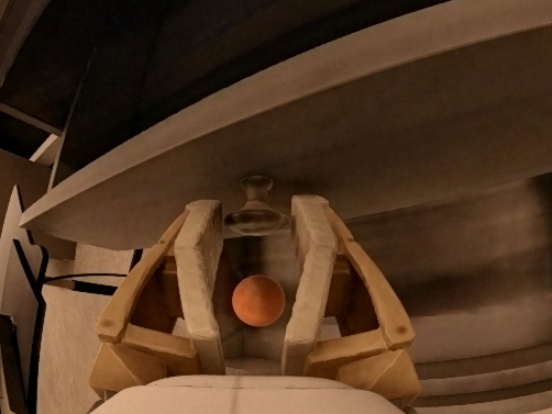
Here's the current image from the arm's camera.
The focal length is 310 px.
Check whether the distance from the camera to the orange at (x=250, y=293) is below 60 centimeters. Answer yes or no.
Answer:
yes
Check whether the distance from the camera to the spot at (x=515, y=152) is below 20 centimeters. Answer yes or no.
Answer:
yes
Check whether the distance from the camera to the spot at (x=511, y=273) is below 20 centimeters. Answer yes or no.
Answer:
no
